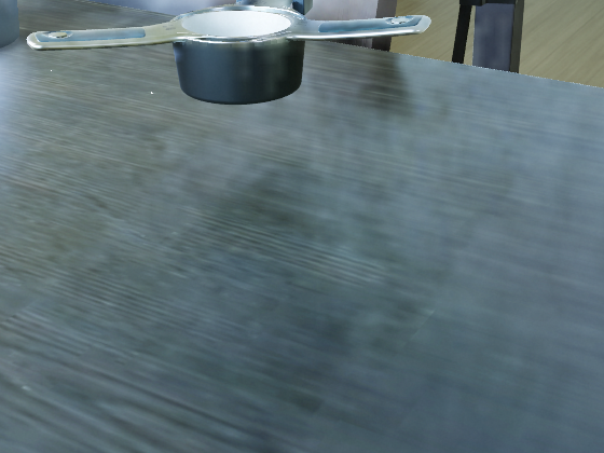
How far away from the viewer does point [587, 121] sit? 597 millimetres
Tell me how far into the scene point [545, 223] sits, measured from the camera. 487 millimetres
What's the distance from my viewpoint to point [146, 270]? 458 millimetres
closest to cam between point [577, 229] and point [38, 395]? Point [38, 395]
I'm checking: point [103, 8] further than 2000 millimetres from the camera? Yes or no? No
Can you tell how far point [406, 297] is from the camera? 432 millimetres
Next, the distance between point [577, 229] and point [587, 121]. 138 millimetres
